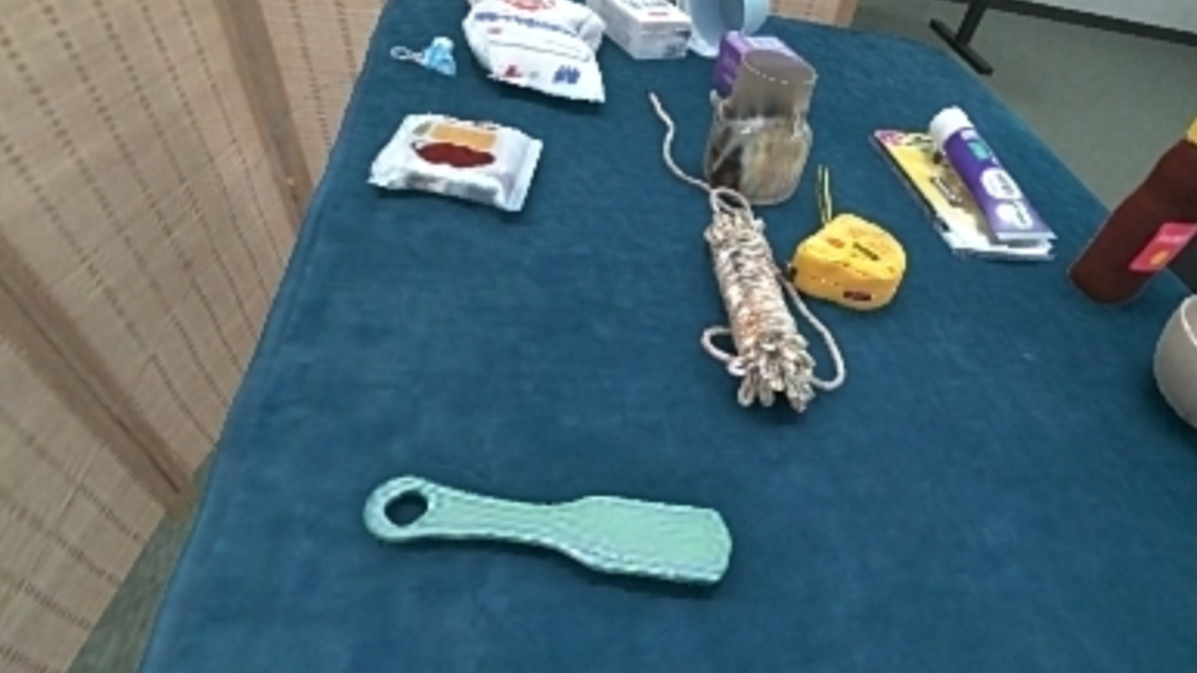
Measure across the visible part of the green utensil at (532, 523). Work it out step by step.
Real size ≈ 16.0 cm
Edge pixels: (366, 502), (731, 550)
Size in pixels = √((731 − 366)² + (550 − 502)²) = 368 px
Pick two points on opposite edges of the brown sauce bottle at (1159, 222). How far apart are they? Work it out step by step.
Real size ≈ 5.5 cm
Edge pixels: (1129, 195), (1184, 244)
Size in pixels = √((1184 − 1129)² + (244 − 195)²) = 74 px
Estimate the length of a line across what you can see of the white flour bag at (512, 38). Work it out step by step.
Real size ≈ 12.0 cm
Edge pixels: (465, 32), (598, 49)
Size in pixels = √((598 − 465)² + (49 − 32)²) = 134 px
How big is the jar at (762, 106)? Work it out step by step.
Real size ≈ 11.4 cm
Edge pixels: (752, 204), (768, 50)
Size in pixels = √((768 − 752)² + (204 − 50)²) = 155 px
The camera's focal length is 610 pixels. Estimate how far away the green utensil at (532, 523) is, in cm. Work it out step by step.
Distance = focal length × real size / size in pixels = 610 × 16.0 / 368 = 26.5 cm
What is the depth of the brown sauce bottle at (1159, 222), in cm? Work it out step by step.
Distance = focal length × real size / size in pixels = 610 × 5.5 / 74 = 45.3 cm
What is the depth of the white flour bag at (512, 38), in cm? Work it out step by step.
Distance = focal length × real size / size in pixels = 610 × 12.0 / 134 = 54.6 cm
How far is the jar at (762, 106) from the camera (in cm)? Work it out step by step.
Distance = focal length × real size / size in pixels = 610 × 11.4 / 155 = 44.9 cm
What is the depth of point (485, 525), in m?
0.26
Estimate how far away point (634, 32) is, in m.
0.61
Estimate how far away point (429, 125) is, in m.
0.43
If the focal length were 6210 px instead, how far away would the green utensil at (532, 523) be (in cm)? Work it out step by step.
Distance = focal length × real size / size in pixels = 6210 × 16.0 / 368 = 270.0 cm
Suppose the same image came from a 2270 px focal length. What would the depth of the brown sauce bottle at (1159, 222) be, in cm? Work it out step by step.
Distance = focal length × real size / size in pixels = 2270 × 5.5 / 74 = 168.7 cm
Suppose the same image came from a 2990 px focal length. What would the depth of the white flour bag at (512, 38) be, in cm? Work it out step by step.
Distance = focal length × real size / size in pixels = 2990 × 12.0 / 134 = 267.8 cm
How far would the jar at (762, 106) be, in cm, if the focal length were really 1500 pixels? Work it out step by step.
Distance = focal length × real size / size in pixels = 1500 × 11.4 / 155 = 110.3 cm
